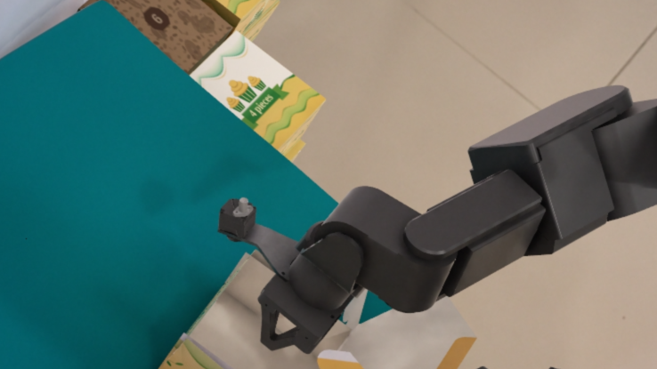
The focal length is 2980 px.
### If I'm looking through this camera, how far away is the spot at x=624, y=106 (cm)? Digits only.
268

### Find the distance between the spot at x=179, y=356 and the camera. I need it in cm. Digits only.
263

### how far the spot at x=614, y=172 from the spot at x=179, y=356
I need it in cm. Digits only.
42

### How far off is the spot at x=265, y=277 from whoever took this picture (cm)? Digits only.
272

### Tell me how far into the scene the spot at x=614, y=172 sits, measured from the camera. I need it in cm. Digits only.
267

